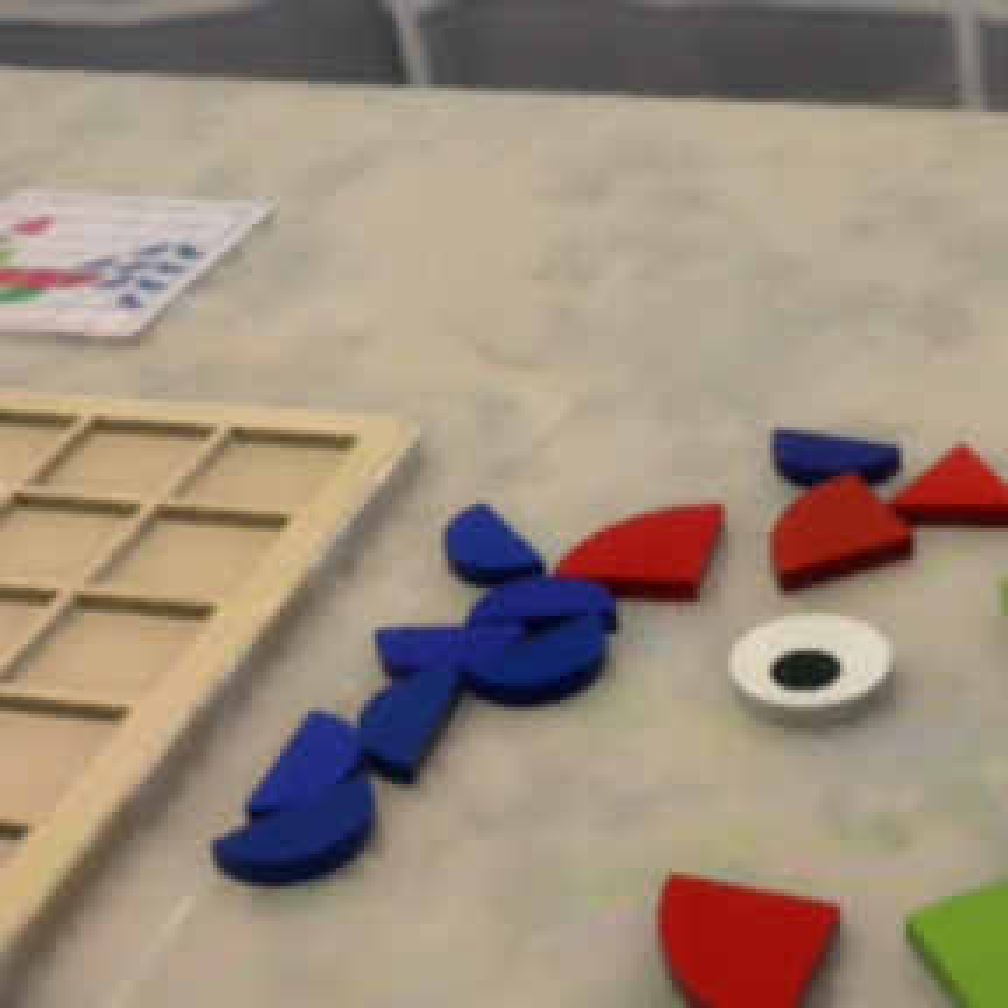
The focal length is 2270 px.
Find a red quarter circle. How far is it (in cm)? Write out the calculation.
Position in the image: (820, 547)
Edges: (770, 547), (891, 512)
Size in pixels = sqrt((891 - 770)**2 + (547 - 512)**2) = 126 px
Actual size ~ 2.2 cm
Depth = focal length * actual size / size in pixels = 2270 * 2.2 / 126 = 39.6 cm
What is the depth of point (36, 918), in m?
0.310
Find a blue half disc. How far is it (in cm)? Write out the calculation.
Position in the image: (526, 596)
Edges: (469, 612), (612, 601)
Size in pixels = sqrt((612 - 469)**2 + (612 - 601)**2) = 143 px
Actual size ~ 2.3 cm
Depth = focal length * actual size / size in pixels = 2270 * 2.3 / 143 = 36.5 cm
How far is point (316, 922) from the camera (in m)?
0.314
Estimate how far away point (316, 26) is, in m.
0.622
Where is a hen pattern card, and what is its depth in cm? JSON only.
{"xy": [99, 260], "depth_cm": 51.2}
